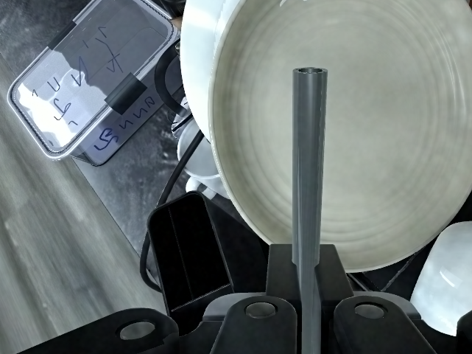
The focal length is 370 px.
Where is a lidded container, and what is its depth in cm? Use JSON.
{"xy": [111, 68], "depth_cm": 54.0}
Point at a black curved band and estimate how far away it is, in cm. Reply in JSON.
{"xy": [168, 56], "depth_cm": 39.6}
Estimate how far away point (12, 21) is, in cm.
80.2
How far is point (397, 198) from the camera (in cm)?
30.8
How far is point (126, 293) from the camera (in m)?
1.476
